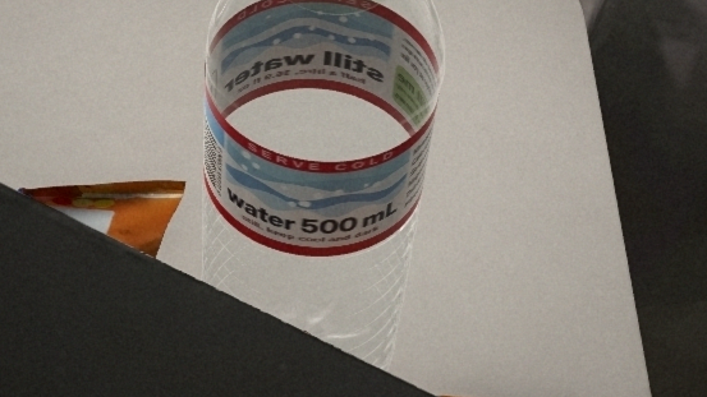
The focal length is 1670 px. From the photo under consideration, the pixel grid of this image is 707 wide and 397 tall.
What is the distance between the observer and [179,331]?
304mm

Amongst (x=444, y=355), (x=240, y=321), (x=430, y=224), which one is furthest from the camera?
(x=430, y=224)

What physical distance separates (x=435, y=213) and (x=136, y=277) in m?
0.29

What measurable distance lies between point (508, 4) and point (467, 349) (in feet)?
0.56

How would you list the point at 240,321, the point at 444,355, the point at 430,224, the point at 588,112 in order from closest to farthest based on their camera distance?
the point at 240,321 < the point at 444,355 < the point at 430,224 < the point at 588,112

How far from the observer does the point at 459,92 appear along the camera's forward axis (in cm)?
63.2

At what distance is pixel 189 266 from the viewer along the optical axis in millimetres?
569

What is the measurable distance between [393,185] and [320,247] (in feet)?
0.09

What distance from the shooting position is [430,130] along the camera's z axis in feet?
1.45

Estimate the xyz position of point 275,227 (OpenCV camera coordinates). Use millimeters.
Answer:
(-21, 8, 446)

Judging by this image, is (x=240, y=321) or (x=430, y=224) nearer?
(x=240, y=321)

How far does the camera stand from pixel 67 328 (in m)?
0.30

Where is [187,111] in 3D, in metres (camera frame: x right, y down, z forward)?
(-0.061, -0.032, 0.615)

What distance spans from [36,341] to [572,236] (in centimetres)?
32.1

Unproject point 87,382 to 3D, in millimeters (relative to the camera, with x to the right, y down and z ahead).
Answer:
(-47, 32, 295)

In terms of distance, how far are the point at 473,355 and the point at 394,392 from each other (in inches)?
10.19

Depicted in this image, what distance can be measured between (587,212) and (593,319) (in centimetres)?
4.8

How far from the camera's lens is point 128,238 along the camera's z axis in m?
0.51

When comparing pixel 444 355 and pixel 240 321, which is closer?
pixel 240 321

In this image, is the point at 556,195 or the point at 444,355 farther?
the point at 556,195

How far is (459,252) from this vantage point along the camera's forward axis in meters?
0.58

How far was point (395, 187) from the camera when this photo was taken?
0.44 metres

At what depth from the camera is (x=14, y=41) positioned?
0.63m
